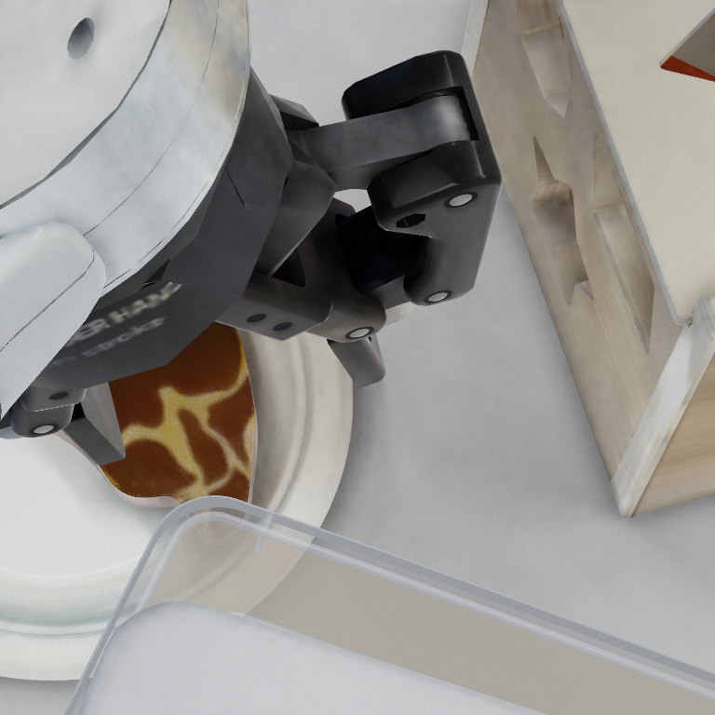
[request] Need to know the nearer one: the spot at (702, 462) or the spot at (329, 263).
[reply] the spot at (329, 263)
[request] Find the real distance, not the image one, between the spot at (329, 263) and the spot at (395, 302).
[reply] 0.024 m
[request] Now determine: the spot at (250, 283) or the spot at (134, 708), which is farther from the camera?
[reply] the spot at (134, 708)
[request] Compute the depth of the spot at (177, 251) in camera coordinates.
[reply] 0.450 m
[request] What's the distance to the spot at (395, 302) from the camera position?
[reply] 0.566 m
[request] What's the distance from my viewpoint to the spot at (474, 223)?
[reply] 0.523 m
